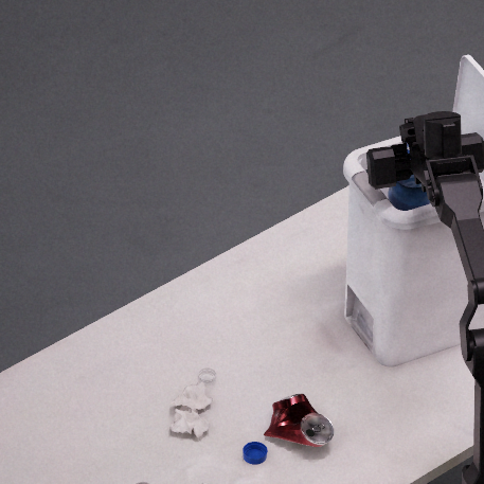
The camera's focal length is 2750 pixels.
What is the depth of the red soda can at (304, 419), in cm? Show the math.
Real size: about 10.3 cm
Edges: (273, 412), (333, 426)
Size in pixels = sqrt((333 - 273)^2 + (426 - 412)^2) = 62 px
Distance = focal length * real size / size in pixels = 2750 * 10.3 / 62 = 456.9 cm
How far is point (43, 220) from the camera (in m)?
5.933
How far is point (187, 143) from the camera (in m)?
6.172
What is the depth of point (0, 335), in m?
5.648
